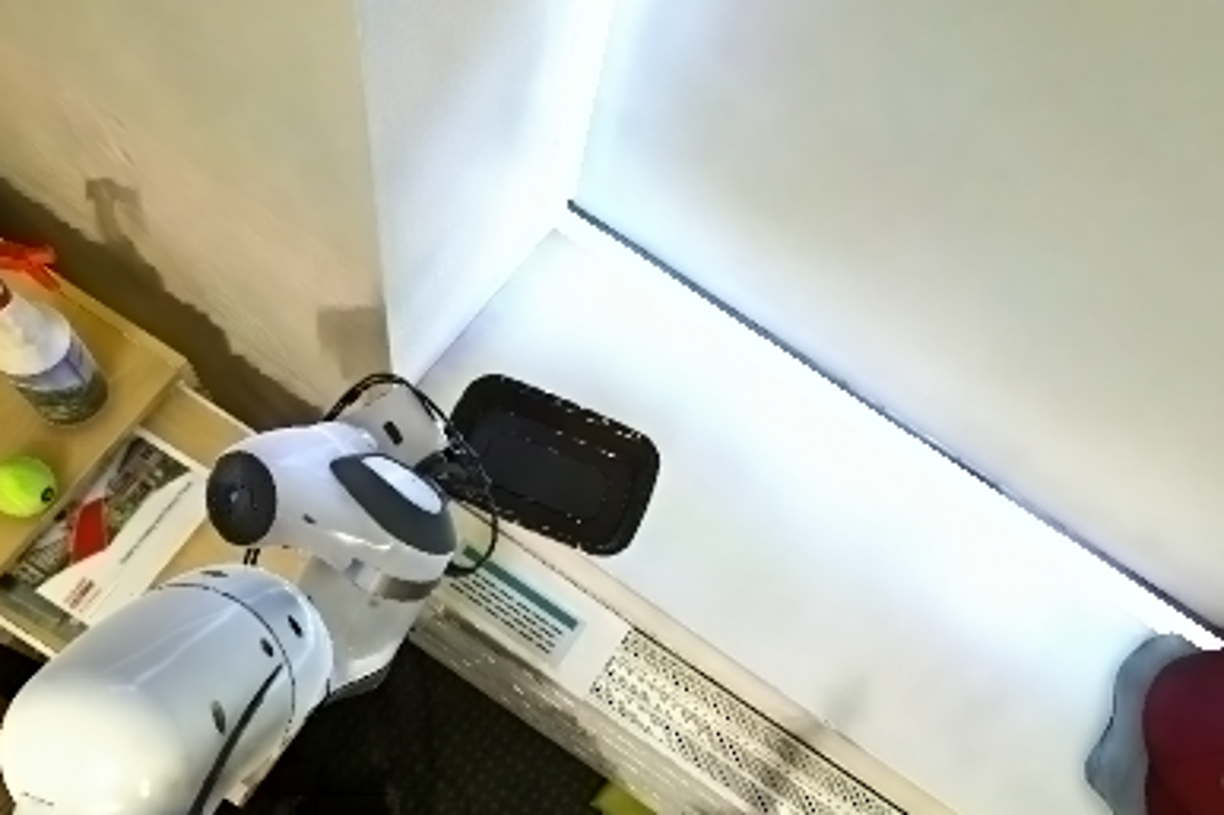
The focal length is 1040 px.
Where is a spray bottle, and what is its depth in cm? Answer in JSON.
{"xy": [33, 340], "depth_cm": 108.1}
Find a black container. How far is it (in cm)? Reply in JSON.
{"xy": [569, 448], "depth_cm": 113.3}
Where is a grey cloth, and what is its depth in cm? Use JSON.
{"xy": [1120, 759], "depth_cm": 123.6}
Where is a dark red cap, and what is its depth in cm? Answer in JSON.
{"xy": [1209, 730], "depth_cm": 116.3}
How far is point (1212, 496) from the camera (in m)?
1.109
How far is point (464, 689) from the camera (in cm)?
193.5
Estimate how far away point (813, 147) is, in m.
1.037
